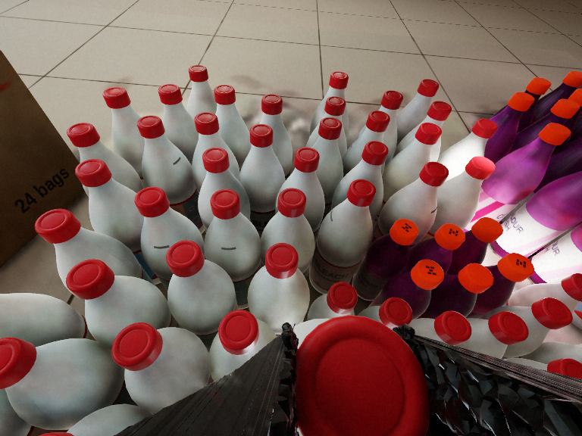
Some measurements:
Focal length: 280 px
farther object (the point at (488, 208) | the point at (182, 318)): the point at (488, 208)
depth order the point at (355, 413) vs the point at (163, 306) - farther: the point at (163, 306)
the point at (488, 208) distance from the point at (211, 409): 56.5 centimeters
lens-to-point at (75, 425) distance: 19.7 centimeters
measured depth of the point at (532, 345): 30.3 centimeters
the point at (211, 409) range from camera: 2.8 centimeters
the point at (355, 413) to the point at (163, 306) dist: 28.0 centimeters
